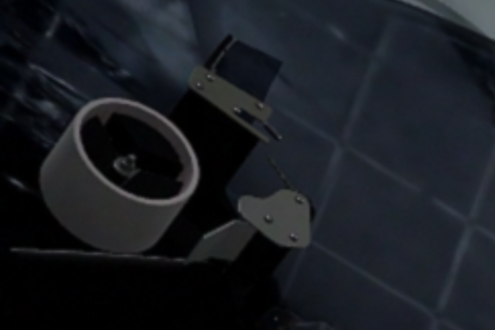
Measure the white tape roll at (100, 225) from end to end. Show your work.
Actual size ≈ 8.3 cm
Edges: (63, 135), (175, 215)
Size in the image = √((175 − 63)² + (215 − 135)²) = 138 px
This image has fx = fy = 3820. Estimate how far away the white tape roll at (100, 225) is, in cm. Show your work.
Depth = focal length × actual size / size in the image = 3820 × 8.3 / 138 = 229.8 cm
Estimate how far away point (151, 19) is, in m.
2.49
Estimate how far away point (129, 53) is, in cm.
245.4
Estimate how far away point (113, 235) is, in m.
2.32
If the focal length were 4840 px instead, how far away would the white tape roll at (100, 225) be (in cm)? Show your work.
Depth = focal length × actual size / size in the image = 4840 × 8.3 / 138 = 291.1 cm
